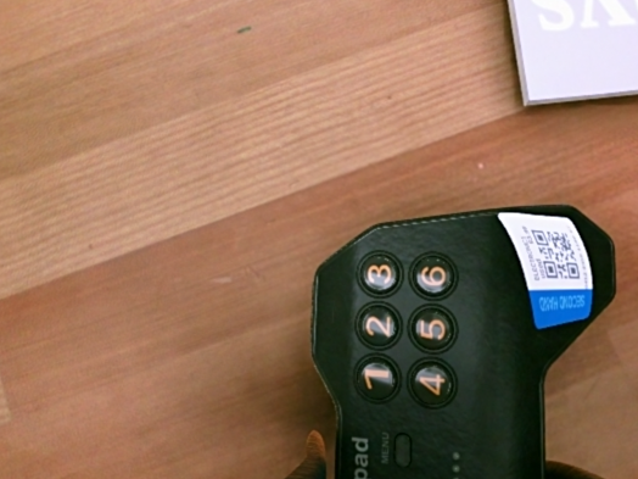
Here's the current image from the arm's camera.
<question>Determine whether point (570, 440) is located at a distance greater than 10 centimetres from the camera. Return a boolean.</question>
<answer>True</answer>
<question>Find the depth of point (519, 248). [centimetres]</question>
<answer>Approximately 12.0 centimetres</answer>
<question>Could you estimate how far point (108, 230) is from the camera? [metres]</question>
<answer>Approximately 0.180 metres</answer>
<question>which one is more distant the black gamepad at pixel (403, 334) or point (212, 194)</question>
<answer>Point (212, 194)</answer>
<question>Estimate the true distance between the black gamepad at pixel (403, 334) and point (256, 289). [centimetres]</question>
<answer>Approximately 7.0 centimetres</answer>
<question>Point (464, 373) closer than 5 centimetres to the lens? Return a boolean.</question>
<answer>False</answer>
